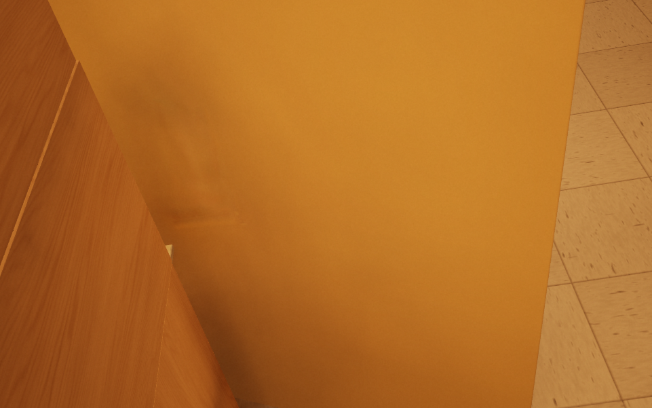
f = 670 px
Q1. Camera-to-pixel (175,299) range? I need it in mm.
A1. 849 mm

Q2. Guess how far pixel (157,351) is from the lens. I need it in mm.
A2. 753 mm

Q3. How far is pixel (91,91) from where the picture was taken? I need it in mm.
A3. 675 mm

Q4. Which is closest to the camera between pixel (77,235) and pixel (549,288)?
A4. Pixel (77,235)

